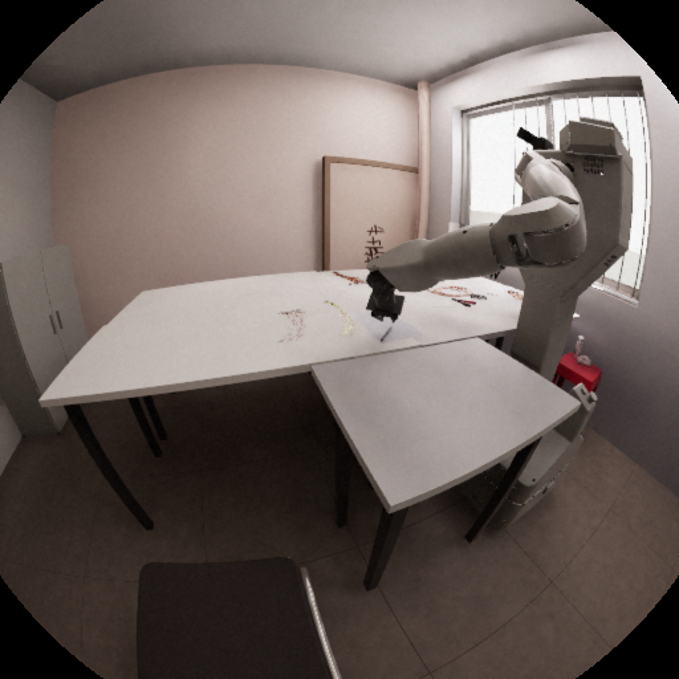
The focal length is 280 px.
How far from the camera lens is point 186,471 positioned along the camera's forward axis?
3.949ft

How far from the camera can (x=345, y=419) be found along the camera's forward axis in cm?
55.2

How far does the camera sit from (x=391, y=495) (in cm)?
38.4

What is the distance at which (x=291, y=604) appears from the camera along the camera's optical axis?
15.38 inches

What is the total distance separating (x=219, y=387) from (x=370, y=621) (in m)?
1.73

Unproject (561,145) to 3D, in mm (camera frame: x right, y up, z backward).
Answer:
(706, 618, -556)

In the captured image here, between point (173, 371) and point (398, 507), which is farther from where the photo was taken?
point (173, 371)

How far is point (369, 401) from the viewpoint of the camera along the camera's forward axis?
60.9 cm

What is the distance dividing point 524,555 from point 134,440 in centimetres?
210.0

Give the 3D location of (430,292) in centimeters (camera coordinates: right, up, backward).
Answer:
(48.9, 25.3, -146.6)

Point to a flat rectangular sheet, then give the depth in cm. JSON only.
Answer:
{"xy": [378, 326], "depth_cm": 98.2}

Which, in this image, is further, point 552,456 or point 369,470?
point 552,456

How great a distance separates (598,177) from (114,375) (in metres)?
1.52

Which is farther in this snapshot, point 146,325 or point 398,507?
point 146,325

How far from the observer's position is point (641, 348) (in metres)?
1.02

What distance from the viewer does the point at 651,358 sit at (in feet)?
3.10

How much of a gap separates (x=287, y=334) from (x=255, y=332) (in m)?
0.12

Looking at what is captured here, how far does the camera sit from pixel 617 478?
3.135ft
